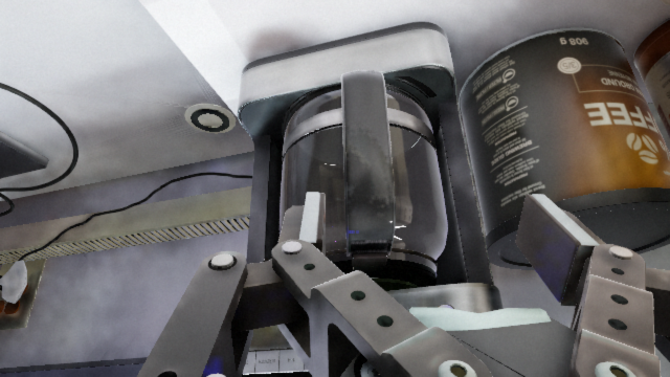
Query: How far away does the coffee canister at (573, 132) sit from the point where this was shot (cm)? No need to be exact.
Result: 33
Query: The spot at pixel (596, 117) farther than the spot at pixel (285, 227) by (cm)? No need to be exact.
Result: 19
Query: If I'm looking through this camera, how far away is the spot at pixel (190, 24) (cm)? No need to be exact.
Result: 36
